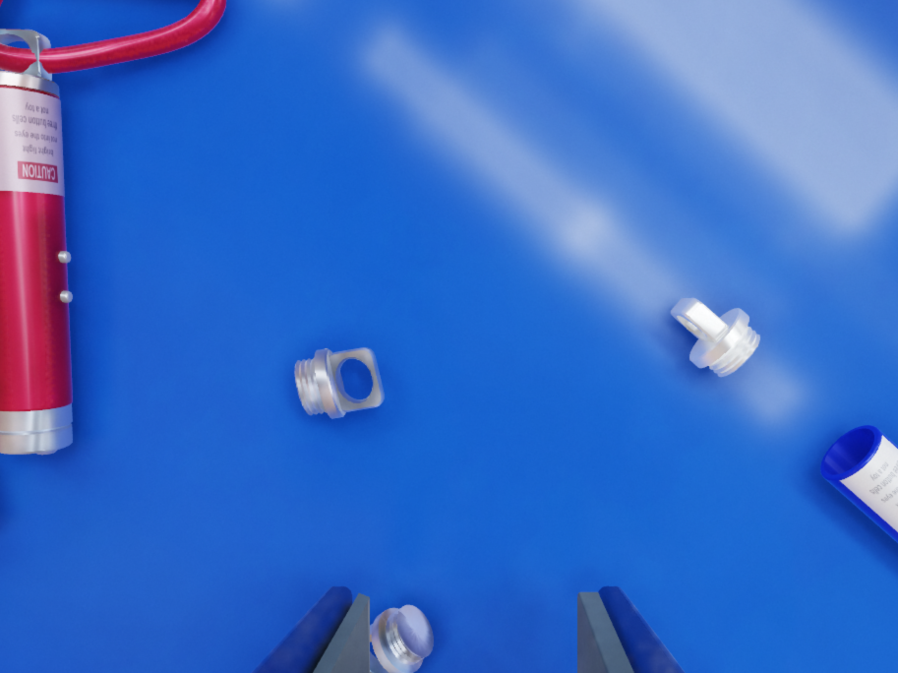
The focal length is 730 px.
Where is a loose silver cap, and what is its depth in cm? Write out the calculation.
Position in the image: (325, 376)
Edges: (297, 391), (379, 371)
Size in pixels = sqrt((379 - 297)^2 + (391 - 371)^2) = 84 px
Real size: about 1.5 cm
Distance from the camera = focal length * real size / size in pixels = 730 * 1.5 / 84 = 13.0 cm
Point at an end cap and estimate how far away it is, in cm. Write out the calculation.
Position in the image: (413, 632)
Edges: (373, 644), (433, 644)
Size in pixels = 433 - 373 = 60 px
Real size: about 1.1 cm
Distance from the camera = focal length * real size / size in pixels = 730 * 1.1 / 60 = 13.4 cm
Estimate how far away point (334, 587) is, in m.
0.108
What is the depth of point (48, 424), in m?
0.129
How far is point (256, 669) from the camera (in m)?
0.080
